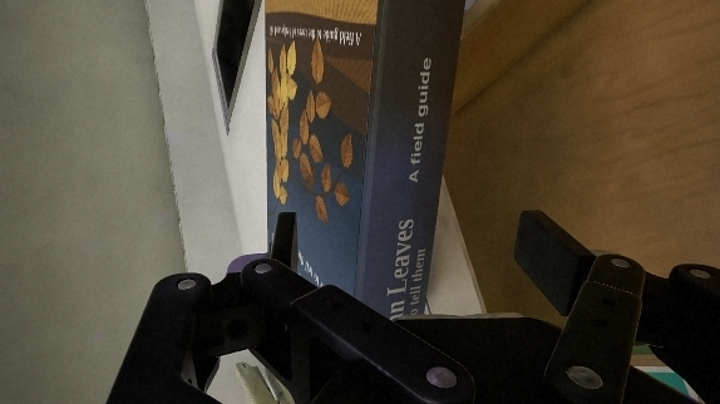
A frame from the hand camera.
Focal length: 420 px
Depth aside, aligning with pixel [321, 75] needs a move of 32 millimetres to the left and 45 millimetres up.
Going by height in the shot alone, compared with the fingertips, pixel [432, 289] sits lower.
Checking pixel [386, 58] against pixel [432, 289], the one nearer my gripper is pixel [386, 58].
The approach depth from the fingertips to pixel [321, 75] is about 105 millimetres.
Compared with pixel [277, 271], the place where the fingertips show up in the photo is higher.
